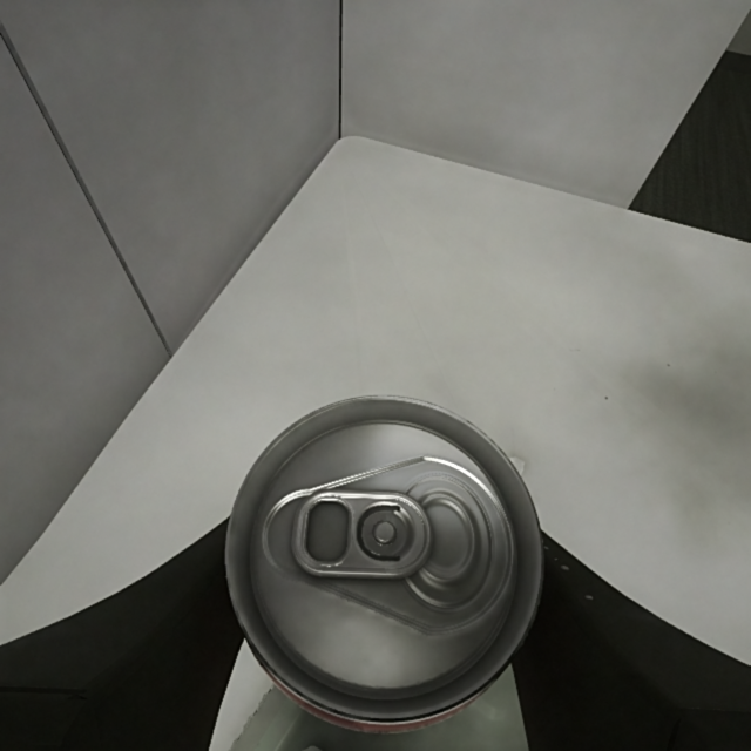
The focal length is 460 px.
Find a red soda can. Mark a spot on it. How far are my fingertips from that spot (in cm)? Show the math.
Where the fingertips would meet: at (380, 539), depth ≈ 11.7 cm
Red soda can: at (345, 601), depth ≈ 7.5 cm
Forward = object depth - fingertip depth = 7.5 - 11.7 = -4.2 cm
Right of the fingertips ≈ -0.6 cm
Down from the fingertips ≈ -0.5 cm
Distance = √(forward² + right² + down²) = √((-4.2)² + (-0.6)² + (-0.5)²) = 4.3 cm
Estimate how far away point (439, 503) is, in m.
0.08
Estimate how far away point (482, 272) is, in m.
0.50
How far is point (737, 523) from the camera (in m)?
0.36
